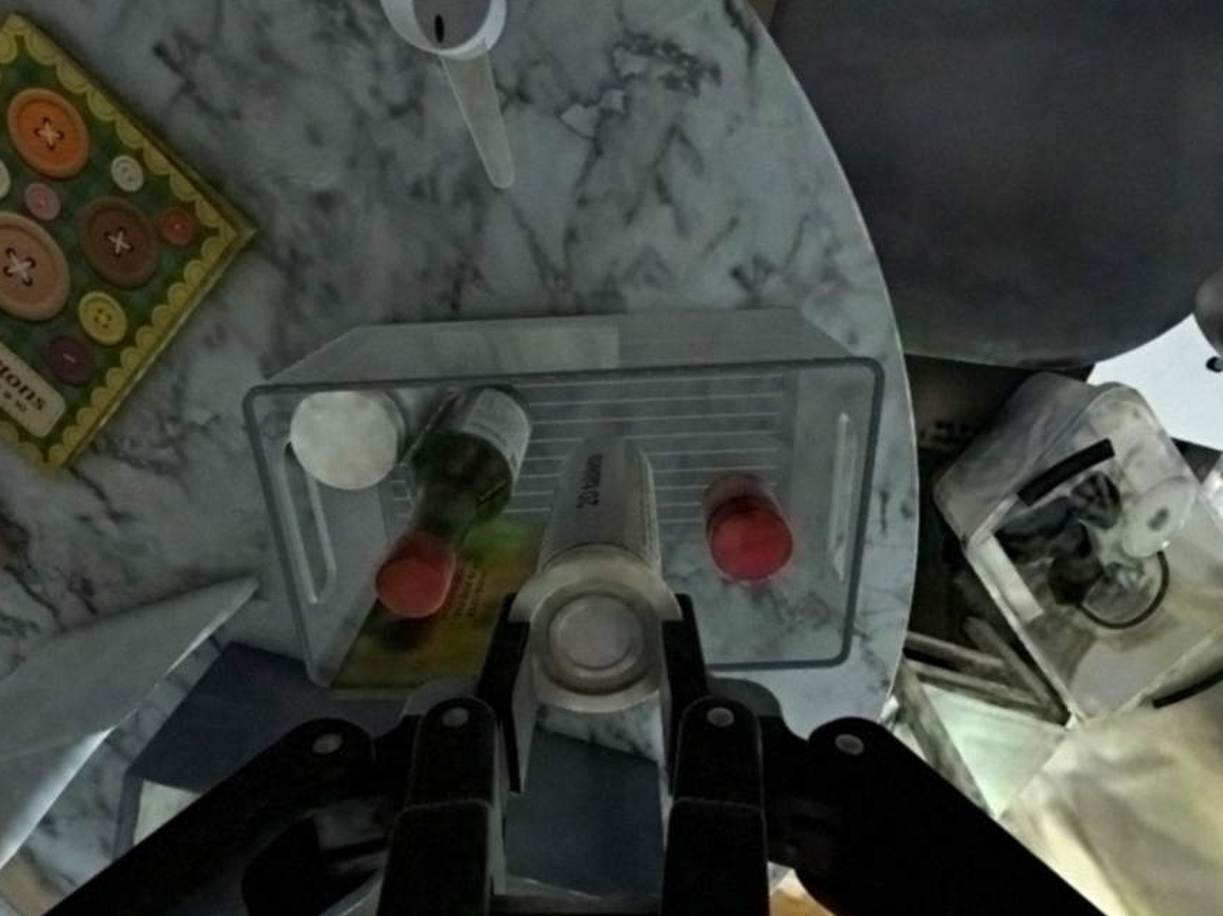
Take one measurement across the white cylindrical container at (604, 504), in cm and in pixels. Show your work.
True span ≈ 2.6 cm
Edge pixels: (552, 502), (654, 507)
Apparent span = √((654 - 552)² + (507 - 502)²) = 102 px
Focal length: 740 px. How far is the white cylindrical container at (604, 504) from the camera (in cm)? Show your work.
Distance from the camera = focal length × true span / apparent span = 740 × 2.6 / 102 = 18.9 cm
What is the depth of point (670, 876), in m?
0.084
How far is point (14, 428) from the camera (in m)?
0.412
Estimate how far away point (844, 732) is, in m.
0.112
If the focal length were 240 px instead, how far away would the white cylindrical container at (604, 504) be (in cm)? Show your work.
Distance from the camera = focal length × true span / apparent span = 240 × 2.6 / 102 = 6.1 cm
